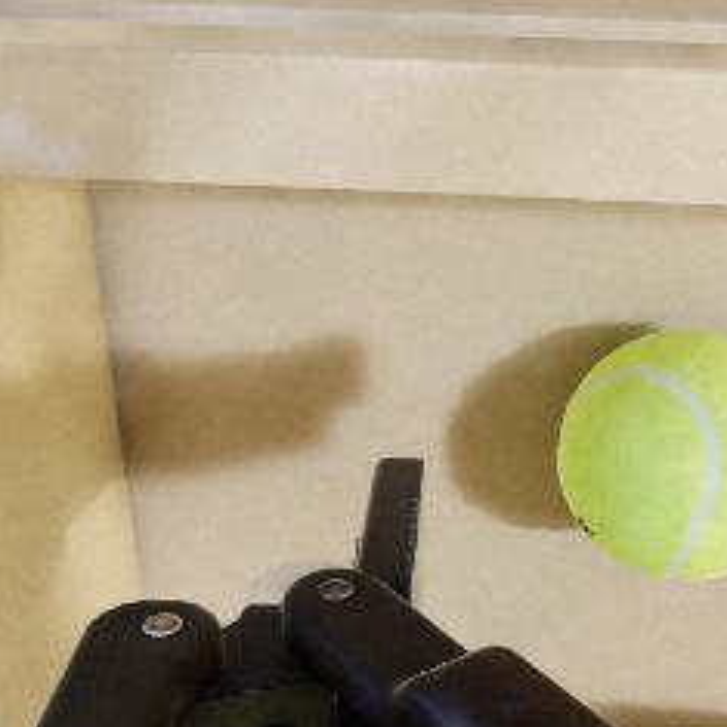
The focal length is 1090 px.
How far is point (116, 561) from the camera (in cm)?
34.0
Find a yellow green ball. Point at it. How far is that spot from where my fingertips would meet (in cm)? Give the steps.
Where the fingertips would meet: at (687, 485), depth: about 17.2 cm
Yellow green ball: at (648, 450), depth: about 26.2 cm
Forward = object depth - fingertip depth = 26.2 - 17.2 = 9.0 cm
Right of the fingertips: about 1.1 cm
Down from the fingertips: about -0.5 cm
Straight-line distance = sqrt(forward^2 + right^2 + down^2) = sqrt(9.0^2 + 1.1^2 + (-0.5)^2) = 9.1 cm
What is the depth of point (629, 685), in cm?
37.4
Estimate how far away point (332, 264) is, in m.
0.306
